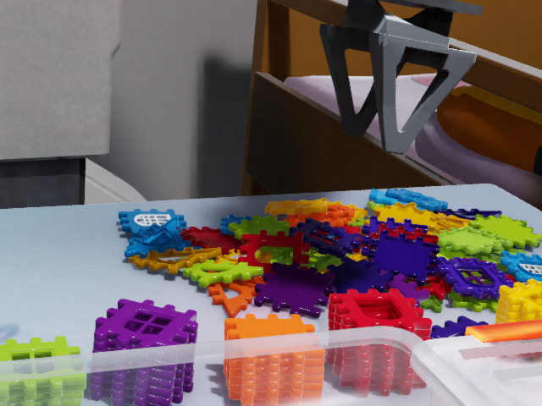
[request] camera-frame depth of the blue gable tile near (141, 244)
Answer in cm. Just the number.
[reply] 75.7
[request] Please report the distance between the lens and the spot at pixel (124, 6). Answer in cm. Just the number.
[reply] 208.6
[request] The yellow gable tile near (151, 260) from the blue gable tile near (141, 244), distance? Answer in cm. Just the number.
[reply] 3.0
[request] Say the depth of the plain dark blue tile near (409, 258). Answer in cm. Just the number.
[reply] 75.1
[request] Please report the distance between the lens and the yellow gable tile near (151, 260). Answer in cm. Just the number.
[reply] 73.1
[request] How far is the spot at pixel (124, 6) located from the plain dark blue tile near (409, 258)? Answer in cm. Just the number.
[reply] 147.7
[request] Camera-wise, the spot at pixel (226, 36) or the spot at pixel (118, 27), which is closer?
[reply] spot at pixel (118, 27)
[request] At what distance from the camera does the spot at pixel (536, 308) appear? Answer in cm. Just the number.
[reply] 64.6
